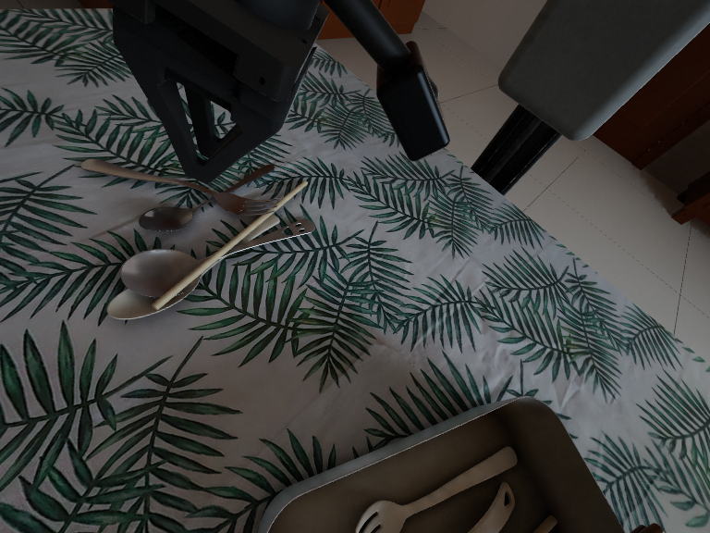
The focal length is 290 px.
Range to the steel spoon at (183, 218) (m)? Roughly is fine. Use a full sentence.

The estimated depth of the steel spoon at (183, 218) from the camera is 0.28 m.

What's the z-distance of the steel fork at (235, 204) from the camera (m)? Roughly is fine. Use a full sentence.

The range from the camera to the steel fork at (235, 204) is 0.30 m.

Depth reading at the beige spoon at (497, 518) (m)? Roughly is fine. Use a full sentence.

In this image, the depth of the beige spoon at (497, 518) is roughly 0.20 m.

Work out how far pixel (667, 375) is from the camera's viewpoint. (in m) Roughly is fine. Use a full sentence.

The camera is separated from pixel (667, 375) by 0.35 m.

